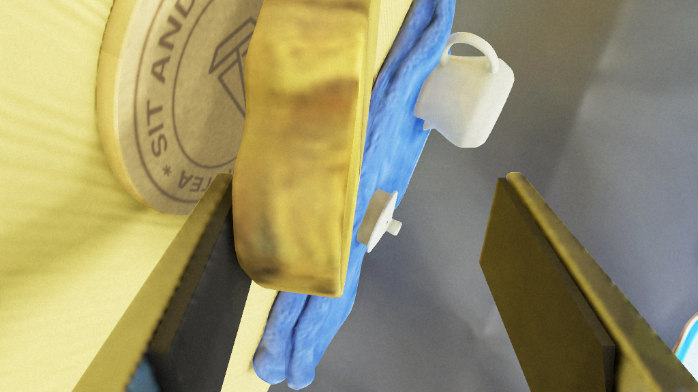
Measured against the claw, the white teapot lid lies right.
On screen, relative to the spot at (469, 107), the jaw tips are lower.
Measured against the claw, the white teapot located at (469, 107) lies right.
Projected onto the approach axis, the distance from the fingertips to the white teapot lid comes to 0.191 meters.
